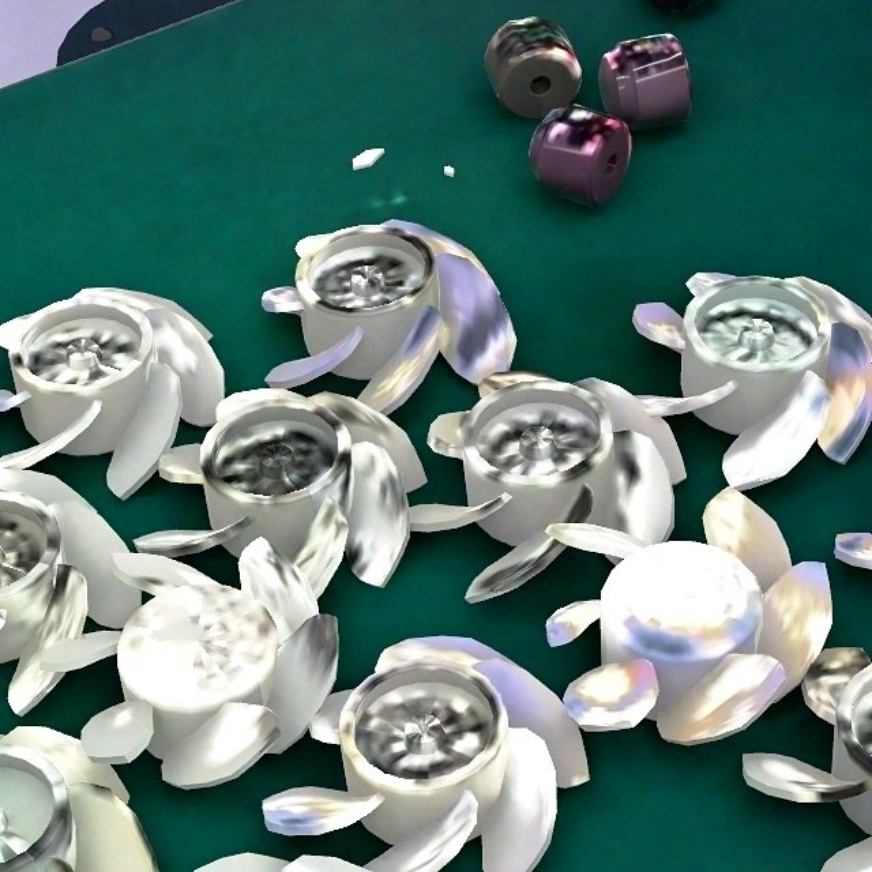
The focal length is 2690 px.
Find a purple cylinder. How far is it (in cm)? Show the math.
Position in the image: (582, 168)
Opposite edges: (564, 198), (593, 110)
Apparent size = sqrt((593 - 564)^2 + (198 - 110)^2) = 93 px
Physical size: about 1.9 cm
Distance = focal length * physical size / apparent size = 2690 * 1.9 / 93 = 55.0 cm
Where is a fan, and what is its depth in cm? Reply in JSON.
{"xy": [203, 679], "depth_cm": 44.8}
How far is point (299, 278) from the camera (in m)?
0.521
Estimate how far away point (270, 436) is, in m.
0.495
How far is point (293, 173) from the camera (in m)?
0.572
